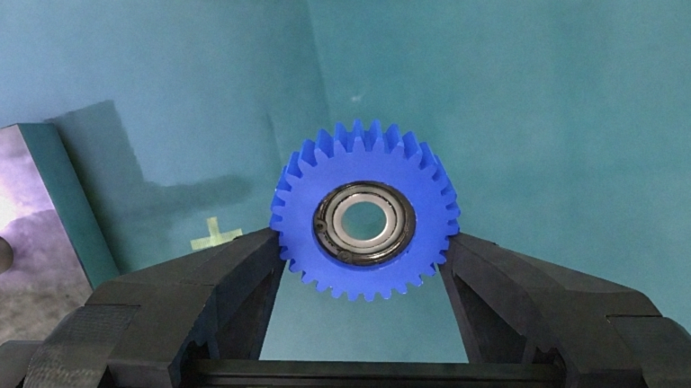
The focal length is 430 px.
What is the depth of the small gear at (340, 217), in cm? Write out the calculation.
True span ≈ 6.0 cm
Edges: (279, 239), (450, 180)
Apparent span = √((450 - 279)² + (239 - 180)²) = 181 px
Distance = focal length × true span / apparent span = 430 × 6.0 / 181 = 14.3 cm
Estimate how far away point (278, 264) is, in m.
0.148
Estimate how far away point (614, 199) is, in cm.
22.9
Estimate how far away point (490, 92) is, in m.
0.216
